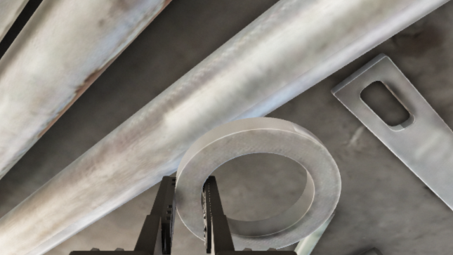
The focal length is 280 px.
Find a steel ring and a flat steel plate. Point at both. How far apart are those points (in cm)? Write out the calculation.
Steel ring: at (289, 146), depth ≈ 13.3 cm
Flat steel plate: at (446, 175), depth ≈ 22.4 cm
Offset in the image plane ≈ 16.2 cm
Depth offset = 22.4 - 13.3 = 9.1 cm
Distance = sqrt(offset in the image plane^2 + depth offset^2) = sqrt(16.2^2 + 9.1^2) = 18.6 cm
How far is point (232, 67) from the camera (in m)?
0.16
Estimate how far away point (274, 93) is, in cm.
15.8
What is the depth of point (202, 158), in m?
0.14
